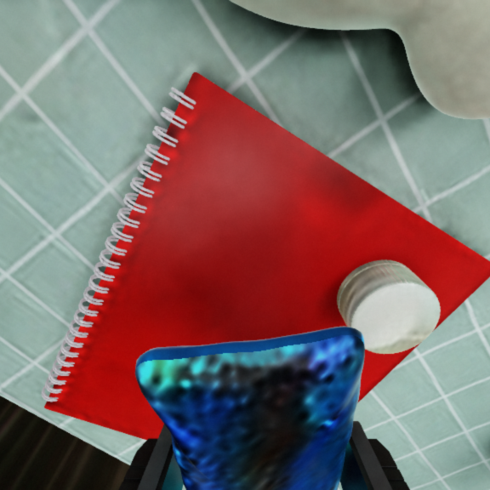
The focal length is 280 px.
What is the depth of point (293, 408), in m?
0.07
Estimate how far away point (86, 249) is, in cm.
14.2
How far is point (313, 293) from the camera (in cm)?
14.5
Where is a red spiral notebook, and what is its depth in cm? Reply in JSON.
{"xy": [241, 262], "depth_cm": 13.6}
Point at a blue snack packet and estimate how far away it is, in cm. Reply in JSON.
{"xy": [237, 395], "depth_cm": 6.8}
